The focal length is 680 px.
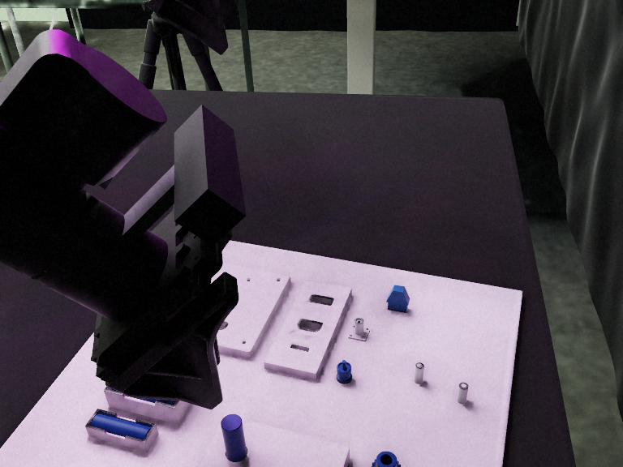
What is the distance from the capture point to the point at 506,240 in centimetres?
74.7

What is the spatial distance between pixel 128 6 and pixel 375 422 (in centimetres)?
140.9

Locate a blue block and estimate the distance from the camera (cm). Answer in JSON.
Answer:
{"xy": [401, 298], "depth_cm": 64.0}

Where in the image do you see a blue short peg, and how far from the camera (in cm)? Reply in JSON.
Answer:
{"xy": [343, 370], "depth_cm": 57.8}

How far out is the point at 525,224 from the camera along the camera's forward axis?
2.521ft

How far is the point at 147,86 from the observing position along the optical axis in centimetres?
117.6

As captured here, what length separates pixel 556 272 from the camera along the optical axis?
1858mm

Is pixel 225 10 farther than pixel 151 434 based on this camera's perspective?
Yes

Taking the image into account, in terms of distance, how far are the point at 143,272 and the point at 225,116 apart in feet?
2.188

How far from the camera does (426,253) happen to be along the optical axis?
28.90 inches

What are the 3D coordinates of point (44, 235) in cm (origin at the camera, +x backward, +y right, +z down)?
(-34.9, -13.8, 0.1)

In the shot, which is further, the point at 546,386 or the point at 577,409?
the point at 577,409

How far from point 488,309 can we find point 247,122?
1.634ft

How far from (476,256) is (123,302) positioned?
447mm

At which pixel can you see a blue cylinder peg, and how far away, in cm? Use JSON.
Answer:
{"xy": [232, 442], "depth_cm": 49.7}

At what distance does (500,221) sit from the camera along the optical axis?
77.5 cm

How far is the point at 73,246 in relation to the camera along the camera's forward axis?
35.7 centimetres

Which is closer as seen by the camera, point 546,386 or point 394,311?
point 546,386

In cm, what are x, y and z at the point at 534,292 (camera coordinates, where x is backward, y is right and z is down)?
(-67.7, 22.4, 5.9)

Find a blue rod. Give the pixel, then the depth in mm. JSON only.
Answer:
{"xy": [113, 424], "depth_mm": 542}

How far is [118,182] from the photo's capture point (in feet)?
2.879
